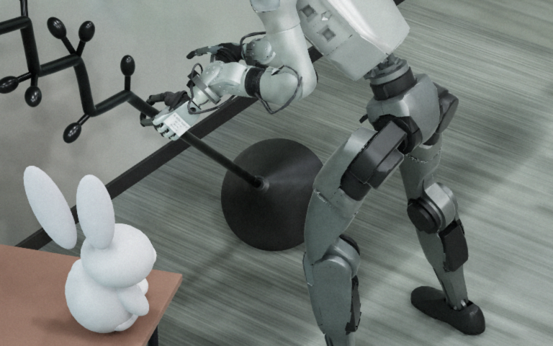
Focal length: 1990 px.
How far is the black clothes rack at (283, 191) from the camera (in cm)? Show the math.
Physical span ≈ 23.5 cm
Edge pixels: (243, 242), (251, 144)
Span in pixels = sqrt((251 - 243)^2 + (242 - 144)^2) = 98 px
Depth = focal length * physical span / span in pixels = 1990 * 23.5 / 98 = 477.2 cm
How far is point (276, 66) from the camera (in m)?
4.142
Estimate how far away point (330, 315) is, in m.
4.145
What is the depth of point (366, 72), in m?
3.865
